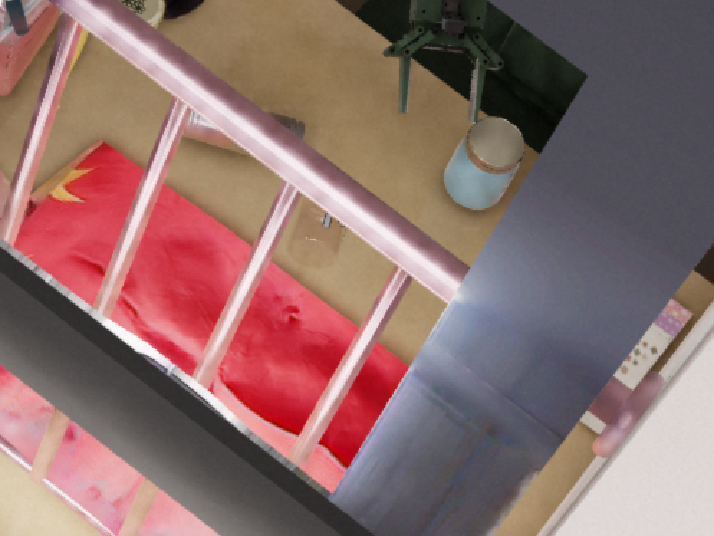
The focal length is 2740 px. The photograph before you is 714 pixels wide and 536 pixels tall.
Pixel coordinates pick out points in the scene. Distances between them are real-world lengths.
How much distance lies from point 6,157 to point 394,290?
3.486 feet

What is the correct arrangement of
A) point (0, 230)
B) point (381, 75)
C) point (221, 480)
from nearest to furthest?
point (221, 480), point (0, 230), point (381, 75)

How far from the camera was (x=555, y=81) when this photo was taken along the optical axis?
12.947 ft

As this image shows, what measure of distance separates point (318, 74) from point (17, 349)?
3.436ft

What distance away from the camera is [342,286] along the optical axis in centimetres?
355.2

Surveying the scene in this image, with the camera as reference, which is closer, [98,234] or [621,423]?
[621,423]

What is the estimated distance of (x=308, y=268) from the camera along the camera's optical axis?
355.2 cm

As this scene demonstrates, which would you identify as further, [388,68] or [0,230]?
[388,68]

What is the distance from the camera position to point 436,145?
3.70 metres

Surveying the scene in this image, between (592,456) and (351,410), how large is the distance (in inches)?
13.14

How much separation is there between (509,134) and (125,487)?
0.73m

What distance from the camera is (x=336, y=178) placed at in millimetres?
2532

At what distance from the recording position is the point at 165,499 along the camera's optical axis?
3.29 metres

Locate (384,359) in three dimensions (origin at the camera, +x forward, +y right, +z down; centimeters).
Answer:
(349.0, 3.5, 11.7)

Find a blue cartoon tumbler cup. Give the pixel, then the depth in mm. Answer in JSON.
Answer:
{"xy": [476, 168], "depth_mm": 3576}

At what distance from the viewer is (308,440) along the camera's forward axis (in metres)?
2.86

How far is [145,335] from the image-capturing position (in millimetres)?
3402

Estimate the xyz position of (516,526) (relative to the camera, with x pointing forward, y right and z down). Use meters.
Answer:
(3.447, 0.201, 0.326)
